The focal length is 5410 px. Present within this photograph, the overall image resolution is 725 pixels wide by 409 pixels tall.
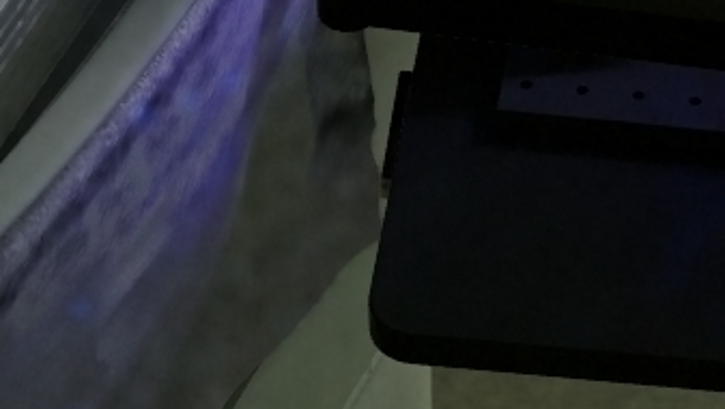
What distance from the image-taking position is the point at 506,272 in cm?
238.3

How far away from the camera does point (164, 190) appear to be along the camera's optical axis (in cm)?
241.4

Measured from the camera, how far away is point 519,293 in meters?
2.374

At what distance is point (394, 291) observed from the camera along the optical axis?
7.798 feet

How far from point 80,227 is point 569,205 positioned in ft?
0.745

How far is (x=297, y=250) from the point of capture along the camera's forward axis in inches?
107.45

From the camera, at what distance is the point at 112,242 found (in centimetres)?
237.9

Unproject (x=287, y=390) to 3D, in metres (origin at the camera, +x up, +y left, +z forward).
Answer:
(-0.099, 0.040, 2.874)

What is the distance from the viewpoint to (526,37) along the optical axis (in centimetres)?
186.5

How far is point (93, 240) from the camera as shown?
2.354 meters

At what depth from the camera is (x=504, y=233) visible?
7.871 ft

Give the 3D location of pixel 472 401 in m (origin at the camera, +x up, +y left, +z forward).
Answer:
(-0.121, -0.067, 3.322)

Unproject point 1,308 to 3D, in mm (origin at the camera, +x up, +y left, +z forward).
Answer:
(-44, 153, 2294)
